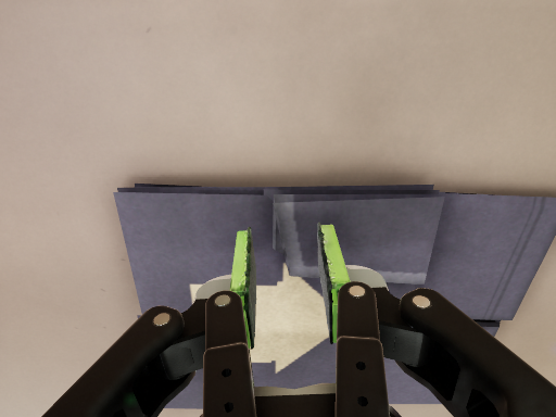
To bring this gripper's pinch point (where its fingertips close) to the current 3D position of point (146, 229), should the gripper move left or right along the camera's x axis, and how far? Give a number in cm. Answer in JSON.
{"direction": "left", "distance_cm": 6.7}

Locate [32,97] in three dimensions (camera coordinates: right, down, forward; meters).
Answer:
(-0.107, -0.048, 0.163)

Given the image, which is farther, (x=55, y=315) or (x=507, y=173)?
(x=55, y=315)

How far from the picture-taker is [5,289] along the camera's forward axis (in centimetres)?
22.0

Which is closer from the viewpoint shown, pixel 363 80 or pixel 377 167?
pixel 363 80

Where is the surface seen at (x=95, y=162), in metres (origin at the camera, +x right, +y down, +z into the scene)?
(-0.087, -0.022, 0.179)

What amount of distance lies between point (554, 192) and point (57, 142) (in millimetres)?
245

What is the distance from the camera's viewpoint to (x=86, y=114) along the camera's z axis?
16.7 centimetres

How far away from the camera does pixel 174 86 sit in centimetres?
16.1

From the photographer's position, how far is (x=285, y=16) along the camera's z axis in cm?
14.8

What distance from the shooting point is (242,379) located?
9.1 cm

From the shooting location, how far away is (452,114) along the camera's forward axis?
0.556ft

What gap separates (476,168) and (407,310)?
106 millimetres

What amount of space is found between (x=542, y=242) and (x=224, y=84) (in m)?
0.18

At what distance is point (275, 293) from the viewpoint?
0.653ft

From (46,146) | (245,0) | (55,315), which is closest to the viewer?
(245,0)

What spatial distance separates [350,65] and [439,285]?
130 mm

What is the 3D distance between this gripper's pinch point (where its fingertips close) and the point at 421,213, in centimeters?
6.1

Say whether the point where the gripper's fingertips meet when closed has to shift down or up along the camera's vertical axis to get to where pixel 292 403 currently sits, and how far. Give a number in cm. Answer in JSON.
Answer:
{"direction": "down", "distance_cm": 3.1}

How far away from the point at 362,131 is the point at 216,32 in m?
0.08

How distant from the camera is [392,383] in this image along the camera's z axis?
242 millimetres

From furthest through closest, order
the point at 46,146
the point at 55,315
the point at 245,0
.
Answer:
the point at 55,315 > the point at 46,146 > the point at 245,0

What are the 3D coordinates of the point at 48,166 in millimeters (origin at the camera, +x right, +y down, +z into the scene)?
(-110, -20, 180)

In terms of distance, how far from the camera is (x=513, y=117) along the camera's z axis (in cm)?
17.1

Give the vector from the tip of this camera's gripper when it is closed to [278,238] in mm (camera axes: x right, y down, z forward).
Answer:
(-4, -3, 11)
